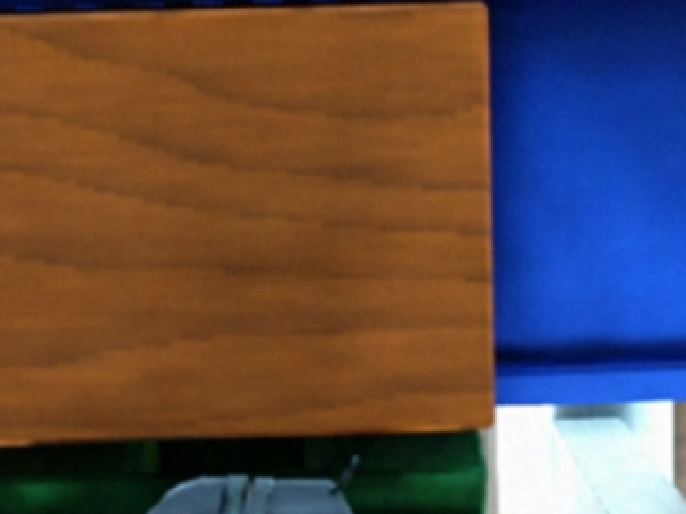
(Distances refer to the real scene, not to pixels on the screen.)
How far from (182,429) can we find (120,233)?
0.013 meters

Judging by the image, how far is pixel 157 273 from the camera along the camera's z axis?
89 mm

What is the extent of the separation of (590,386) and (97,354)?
1.50 inches

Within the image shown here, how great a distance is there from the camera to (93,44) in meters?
0.087

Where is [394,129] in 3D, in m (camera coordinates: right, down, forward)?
(0.003, -0.008, 0.088)

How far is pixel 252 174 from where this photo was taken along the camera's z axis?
8.8cm

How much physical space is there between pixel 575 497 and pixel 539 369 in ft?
0.405

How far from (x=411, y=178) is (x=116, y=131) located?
18 mm

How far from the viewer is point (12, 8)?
104mm

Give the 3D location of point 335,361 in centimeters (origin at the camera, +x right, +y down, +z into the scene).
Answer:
(0.0, 0.6, 9.0)

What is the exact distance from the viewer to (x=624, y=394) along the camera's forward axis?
4.28 inches

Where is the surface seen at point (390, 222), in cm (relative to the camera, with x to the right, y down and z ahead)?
(0.3, -0.2, 8.9)

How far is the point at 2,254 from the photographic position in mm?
89

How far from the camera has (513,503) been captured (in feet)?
0.828

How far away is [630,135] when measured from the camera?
0.108m

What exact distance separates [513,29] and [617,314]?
23 millimetres

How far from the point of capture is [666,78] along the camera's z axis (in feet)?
0.354
